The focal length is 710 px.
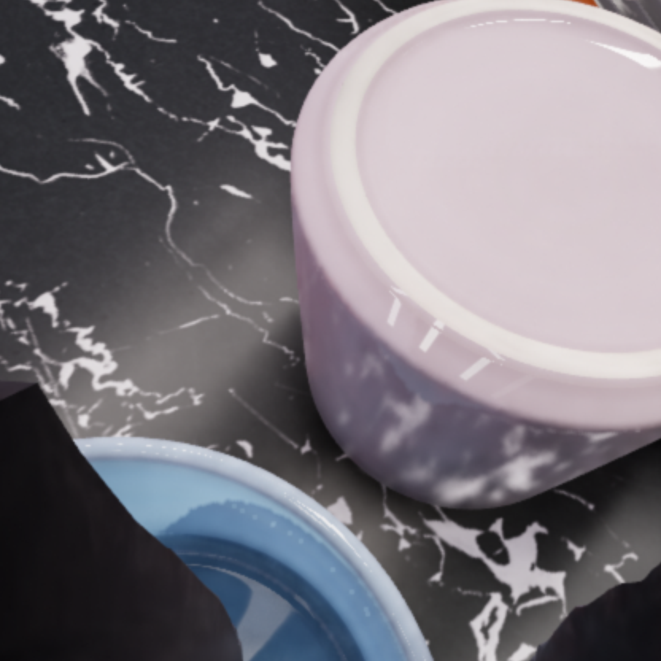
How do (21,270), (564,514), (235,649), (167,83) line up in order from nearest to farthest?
(235,649)
(564,514)
(21,270)
(167,83)

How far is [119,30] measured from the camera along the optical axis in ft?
0.858

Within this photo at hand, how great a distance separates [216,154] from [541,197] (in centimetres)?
13.3

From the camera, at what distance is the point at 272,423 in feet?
0.644

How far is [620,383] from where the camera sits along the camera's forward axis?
112 mm

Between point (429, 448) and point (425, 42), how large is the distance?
0.269 ft

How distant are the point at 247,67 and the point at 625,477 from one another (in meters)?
0.186

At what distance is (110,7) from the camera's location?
0.267 meters

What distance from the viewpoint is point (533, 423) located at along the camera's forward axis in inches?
4.48

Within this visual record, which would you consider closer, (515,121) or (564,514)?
(515,121)

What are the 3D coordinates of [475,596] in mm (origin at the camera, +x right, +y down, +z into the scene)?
(37, 68, 179)

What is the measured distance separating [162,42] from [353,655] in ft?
0.700

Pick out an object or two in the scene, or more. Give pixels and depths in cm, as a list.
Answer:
- mauve mug (463, 247): 12.6 cm

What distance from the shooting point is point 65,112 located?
242 mm

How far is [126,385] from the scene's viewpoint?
19.8cm

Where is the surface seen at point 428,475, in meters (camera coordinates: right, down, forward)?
(0.022, 0.033, 0.161)

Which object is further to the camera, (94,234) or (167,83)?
(167,83)

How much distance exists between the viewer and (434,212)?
0.423ft
